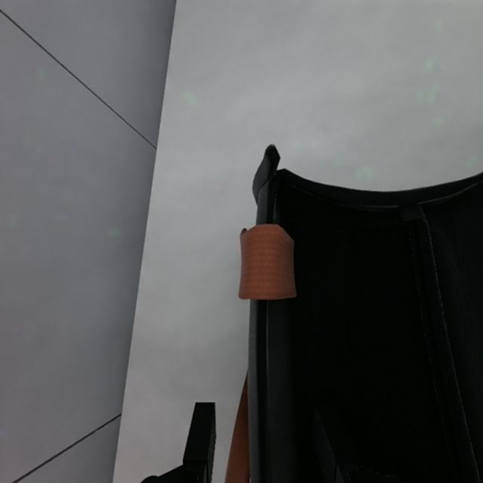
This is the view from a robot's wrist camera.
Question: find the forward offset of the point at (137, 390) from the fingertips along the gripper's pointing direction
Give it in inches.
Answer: 5.8 inches

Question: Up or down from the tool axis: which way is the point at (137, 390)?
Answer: down

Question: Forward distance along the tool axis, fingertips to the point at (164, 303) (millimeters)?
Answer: 179 millimeters

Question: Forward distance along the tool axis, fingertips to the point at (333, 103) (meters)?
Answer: 0.213 meters

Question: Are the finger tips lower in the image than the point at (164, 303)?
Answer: yes

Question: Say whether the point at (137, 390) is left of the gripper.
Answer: yes

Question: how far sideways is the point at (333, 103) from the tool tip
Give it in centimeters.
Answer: 9.9 centimeters right

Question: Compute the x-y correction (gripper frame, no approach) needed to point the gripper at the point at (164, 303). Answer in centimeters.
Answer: 10.4 centimeters left; 4.2 centimeters down

